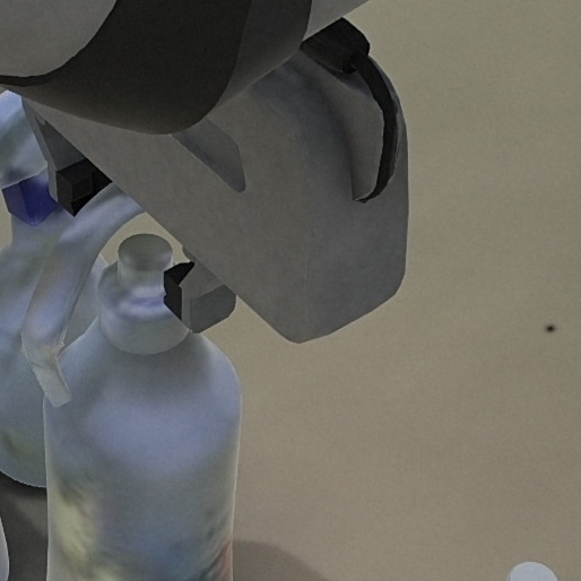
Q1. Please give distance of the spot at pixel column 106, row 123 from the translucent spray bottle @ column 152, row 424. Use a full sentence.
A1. In the real scene, the spot at pixel column 106, row 123 and the translucent spray bottle @ column 152, row 424 are separated by 267 mm, point to point.

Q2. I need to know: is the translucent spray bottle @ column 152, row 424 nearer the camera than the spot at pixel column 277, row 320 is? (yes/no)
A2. no

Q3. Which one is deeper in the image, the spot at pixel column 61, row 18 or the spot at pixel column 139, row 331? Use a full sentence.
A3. Of the two, the spot at pixel column 139, row 331 and the spot at pixel column 61, row 18, the farther is the spot at pixel column 139, row 331.

